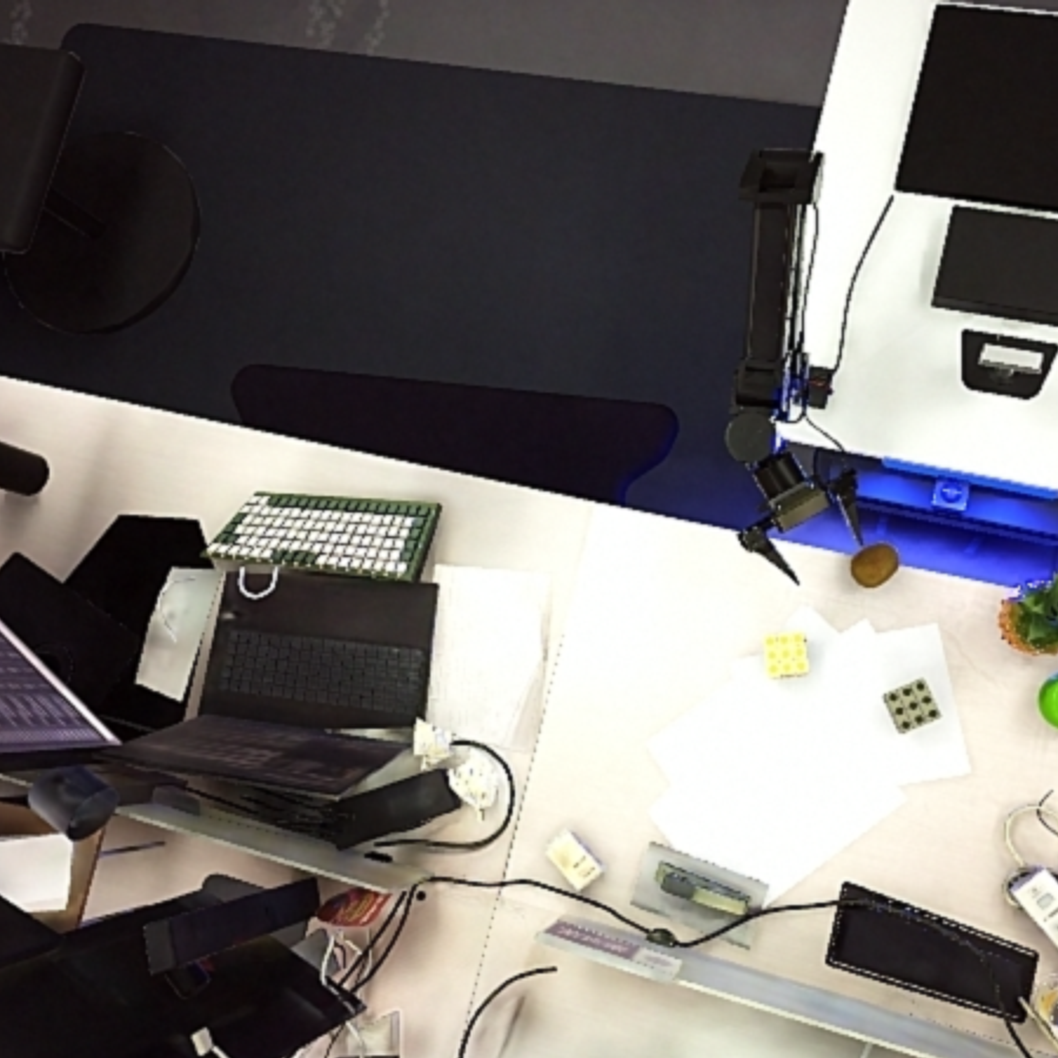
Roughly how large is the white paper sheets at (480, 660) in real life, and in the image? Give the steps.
Physical span ≈ 25.8 cm
Endpoints: (471, 740), (492, 569)
Apparent span = √((492 − 471)² + (740 − 569)²) = 172 px
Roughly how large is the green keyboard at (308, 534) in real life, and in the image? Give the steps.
Physical span ≈ 34.4 cm
Endpoints: (221, 529), (432, 542)
Apparent span = √((432 − 221)² + (542 − 529)²) = 211 px
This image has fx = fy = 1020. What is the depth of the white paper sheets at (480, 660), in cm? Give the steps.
Depth = focal length × physical span ÷ apparent span = 1020 × 25.8 ÷ 172 = 153.0 cm
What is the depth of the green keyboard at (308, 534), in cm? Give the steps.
Depth = focal length × physical span ÷ apparent span = 1020 × 34.4 ÷ 211 = 166.3 cm
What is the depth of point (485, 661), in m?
1.534
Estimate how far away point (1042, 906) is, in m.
1.306
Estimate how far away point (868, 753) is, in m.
1.414
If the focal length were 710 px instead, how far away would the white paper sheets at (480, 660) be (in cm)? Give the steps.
Depth = focal length × physical span ÷ apparent span = 710 × 25.8 ÷ 172 = 106.5 cm
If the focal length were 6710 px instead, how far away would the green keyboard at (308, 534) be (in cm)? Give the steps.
Depth = focal length × physical span ÷ apparent span = 6710 × 34.4 ÷ 211 = 1094.0 cm
